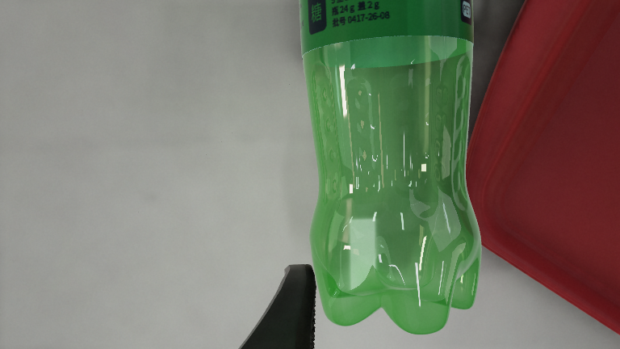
(1) Quick one: depth of pixel (195, 159)?
Solution: about 20.8cm
(2) Now determine: pixel (101, 191) or the green bottle at (376, 230), which is farther from the camera?
Solution: pixel (101, 191)
(3) Estimate, in the real 3D scene, the distance from pixel (298, 341) to the green bottle at (376, 230).
Solution: about 7.7cm
(4) Camera distance of pixel (39, 294)?
Solution: about 20.6cm
(5) camera to pixel (298, 341) distance pls
Solution: about 8.3cm
